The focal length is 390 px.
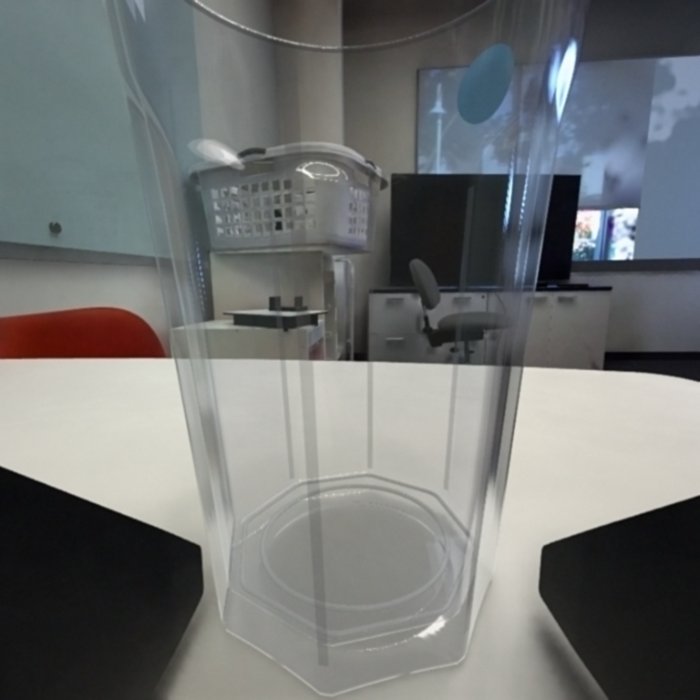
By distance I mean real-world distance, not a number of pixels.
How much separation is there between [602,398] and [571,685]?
201 millimetres

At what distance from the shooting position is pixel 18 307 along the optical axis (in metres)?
0.80

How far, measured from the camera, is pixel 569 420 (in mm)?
201

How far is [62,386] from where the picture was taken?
0.932 ft

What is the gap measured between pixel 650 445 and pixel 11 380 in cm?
41.9

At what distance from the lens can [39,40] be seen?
2.693 ft

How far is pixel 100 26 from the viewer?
1.00 meters

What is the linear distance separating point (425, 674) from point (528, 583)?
0.04 metres

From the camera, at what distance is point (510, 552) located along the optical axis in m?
0.11

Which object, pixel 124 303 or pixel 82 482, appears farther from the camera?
pixel 124 303

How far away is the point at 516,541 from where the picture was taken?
111mm

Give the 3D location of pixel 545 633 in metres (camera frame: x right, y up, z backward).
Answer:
(0.042, -0.060, -0.082)

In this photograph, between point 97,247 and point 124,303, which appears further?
point 124,303

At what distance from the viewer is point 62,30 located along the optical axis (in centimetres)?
88.1

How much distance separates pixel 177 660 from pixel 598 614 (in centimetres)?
8.0

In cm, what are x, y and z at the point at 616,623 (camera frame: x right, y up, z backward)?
(4.2, -4.3, -6.1)

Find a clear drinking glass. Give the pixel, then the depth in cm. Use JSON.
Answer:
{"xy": [369, 460], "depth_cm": 6.0}

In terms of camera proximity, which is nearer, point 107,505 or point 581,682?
point 581,682
